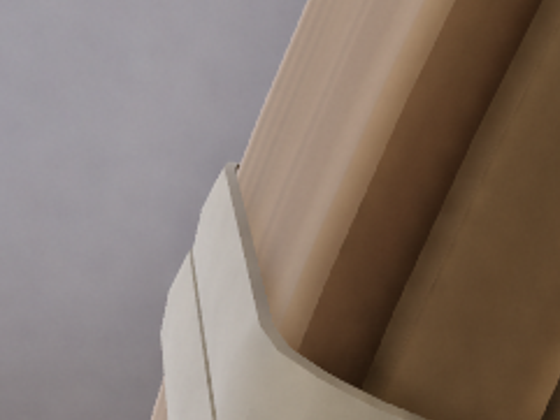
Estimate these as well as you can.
From the viewpoint of this photo, the point at 142,56 is 0.120 metres away.
Measured in 3D, the distance from the point at 110,342 to the point at 117,89 is 0.019 metres.
The point at 117,89 has a depth from the camera of 0.121 metres.
The estimated depth of the point at 33,258 from the camera is 0.124 metres.
